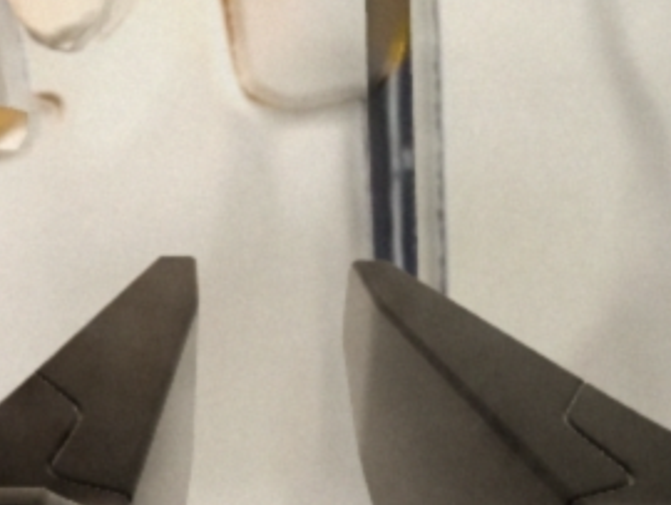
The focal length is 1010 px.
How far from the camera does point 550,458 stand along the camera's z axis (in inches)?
2.74

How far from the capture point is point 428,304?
0.321 feet

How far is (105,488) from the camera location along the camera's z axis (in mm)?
61

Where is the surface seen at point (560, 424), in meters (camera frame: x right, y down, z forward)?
(0.016, 0.012, 0.075)

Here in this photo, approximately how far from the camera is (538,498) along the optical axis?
6.9 centimetres

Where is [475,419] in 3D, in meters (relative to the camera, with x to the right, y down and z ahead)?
(0.010, 0.012, 0.077)

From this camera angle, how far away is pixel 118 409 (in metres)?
0.071

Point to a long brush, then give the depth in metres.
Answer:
(393,33), 0.192 metres

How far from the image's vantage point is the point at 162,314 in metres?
0.090

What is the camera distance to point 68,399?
73mm

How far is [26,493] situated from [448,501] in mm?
51

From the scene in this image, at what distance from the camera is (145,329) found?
0.086 meters
